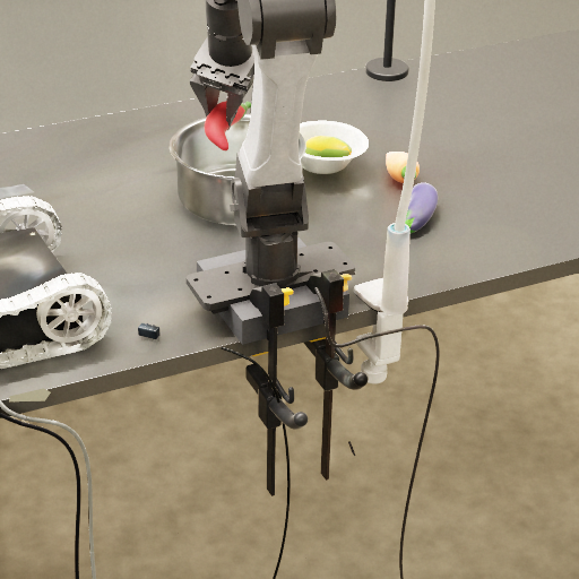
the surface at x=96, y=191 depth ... 1.99m
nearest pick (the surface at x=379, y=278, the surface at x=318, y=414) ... the surface at x=379, y=278
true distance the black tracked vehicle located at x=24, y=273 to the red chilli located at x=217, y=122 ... 0.35m
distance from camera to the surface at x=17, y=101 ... 2.22m
